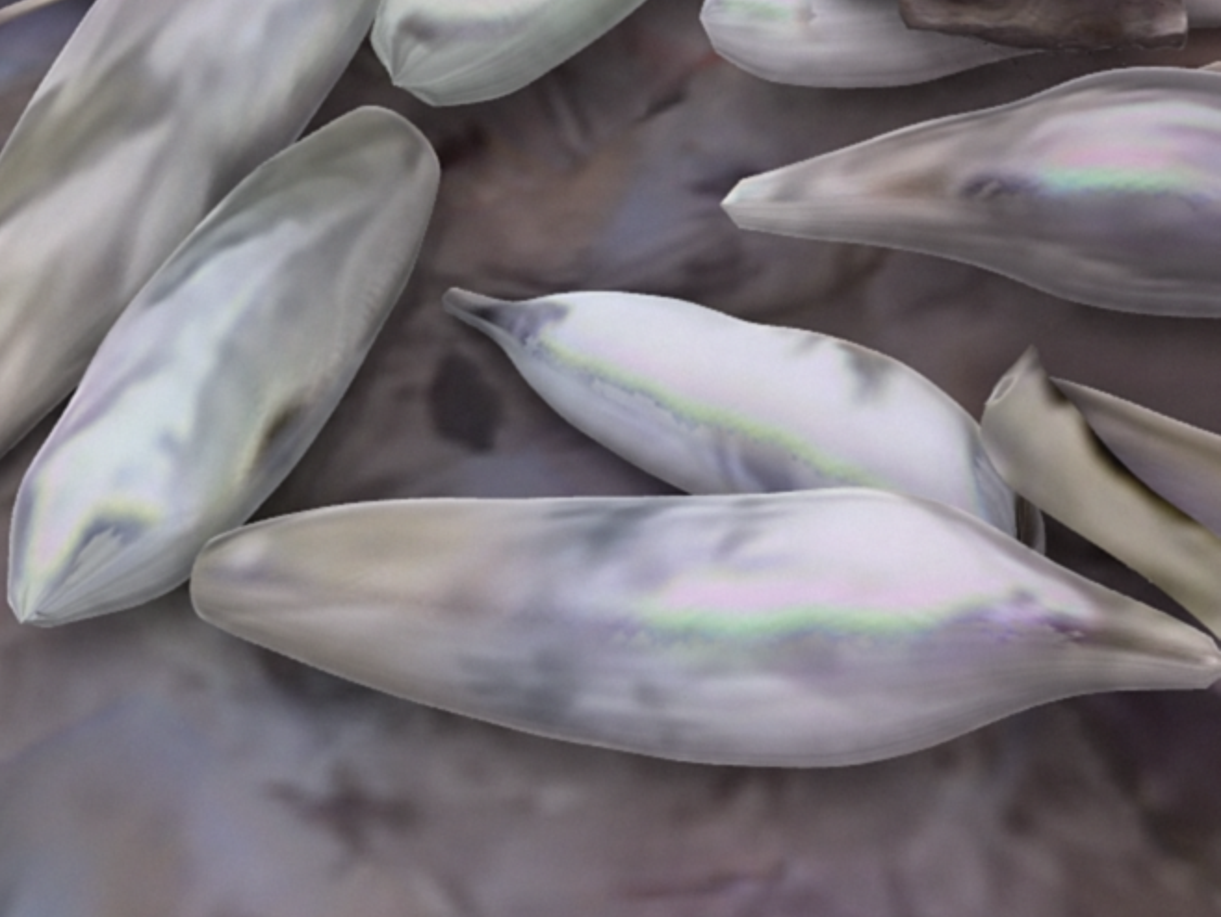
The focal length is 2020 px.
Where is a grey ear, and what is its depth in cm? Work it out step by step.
Position in the image: (624, 645)
Edge pixels: (254, 642), (1172, 617)
Span in pixels = sqrt((1172 - 254)^2 + (642 - 617)^2) = 918 px
Real span: about 20.1 cm
Depth = focal length * real span / span in pixels = 2020 * 20.1 / 918 = 44.2 cm
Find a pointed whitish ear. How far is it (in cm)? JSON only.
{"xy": [667, 359], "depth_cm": 48.5}
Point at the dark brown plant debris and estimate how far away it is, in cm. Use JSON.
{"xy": [1012, 10], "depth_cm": 50.3}
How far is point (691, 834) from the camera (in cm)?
43.7
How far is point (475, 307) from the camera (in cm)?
53.5
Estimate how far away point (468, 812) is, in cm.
45.7
